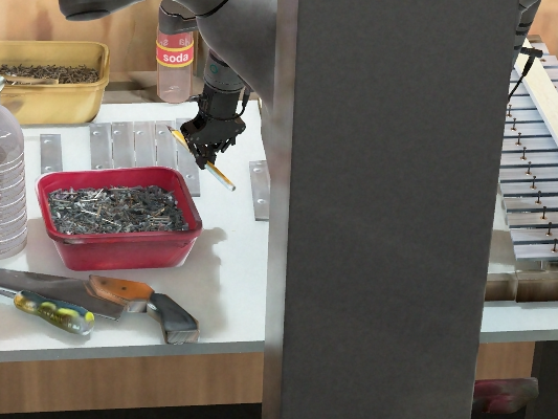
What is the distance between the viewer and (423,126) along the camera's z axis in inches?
77.93

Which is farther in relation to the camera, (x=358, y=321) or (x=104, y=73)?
(x=104, y=73)

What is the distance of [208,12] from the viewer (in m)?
2.132

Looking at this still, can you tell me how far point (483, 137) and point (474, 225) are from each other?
0.111 m

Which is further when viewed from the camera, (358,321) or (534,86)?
(534,86)

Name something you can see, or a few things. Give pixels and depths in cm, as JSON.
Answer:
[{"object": "yellow pencil", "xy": [221, 177], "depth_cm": 254.4}]

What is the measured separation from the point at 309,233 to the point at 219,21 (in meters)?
0.270

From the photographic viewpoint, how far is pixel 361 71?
6.345 ft

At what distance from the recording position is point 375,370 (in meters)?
2.153

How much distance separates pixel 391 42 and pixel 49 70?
1093 mm

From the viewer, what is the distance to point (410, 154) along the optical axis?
6.552 feet

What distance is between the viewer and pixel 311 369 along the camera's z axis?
2141 millimetres

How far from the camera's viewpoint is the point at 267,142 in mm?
2246

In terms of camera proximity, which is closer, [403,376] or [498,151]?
[498,151]

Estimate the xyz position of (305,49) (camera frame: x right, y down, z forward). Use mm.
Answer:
(26, -159, 1911)

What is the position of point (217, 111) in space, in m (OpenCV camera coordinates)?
(-0.081, -0.128, 2.505)

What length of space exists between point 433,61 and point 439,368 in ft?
1.311

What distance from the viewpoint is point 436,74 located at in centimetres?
194.7
